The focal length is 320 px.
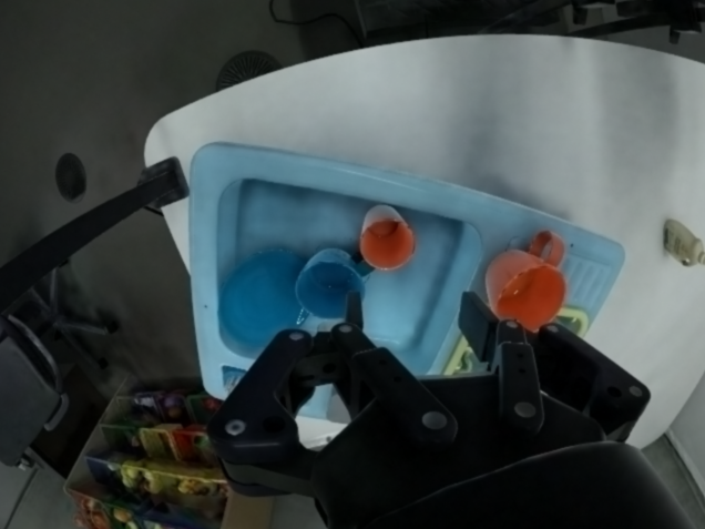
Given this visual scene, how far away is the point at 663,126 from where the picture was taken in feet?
0.813

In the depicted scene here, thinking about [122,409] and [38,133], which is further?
[122,409]

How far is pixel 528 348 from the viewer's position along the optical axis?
0.094 m

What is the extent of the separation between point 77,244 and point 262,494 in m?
0.188

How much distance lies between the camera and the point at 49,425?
30.37 inches

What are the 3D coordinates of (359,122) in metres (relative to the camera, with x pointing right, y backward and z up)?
(0.007, -0.274, 0.131)

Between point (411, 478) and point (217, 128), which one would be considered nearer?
point (411, 478)

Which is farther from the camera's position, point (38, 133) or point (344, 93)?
point (38, 133)

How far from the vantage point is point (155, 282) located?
1111 mm

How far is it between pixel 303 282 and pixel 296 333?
16.6 cm

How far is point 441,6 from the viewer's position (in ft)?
1.798

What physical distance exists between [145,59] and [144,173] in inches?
33.72

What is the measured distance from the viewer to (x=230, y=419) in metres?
0.071

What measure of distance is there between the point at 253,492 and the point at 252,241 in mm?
240

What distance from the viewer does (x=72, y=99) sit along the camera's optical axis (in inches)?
29.73

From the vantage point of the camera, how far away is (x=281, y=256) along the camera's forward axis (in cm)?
27.7

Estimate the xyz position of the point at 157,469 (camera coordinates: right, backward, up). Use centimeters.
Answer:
(-71.7, -84.3, -75.5)
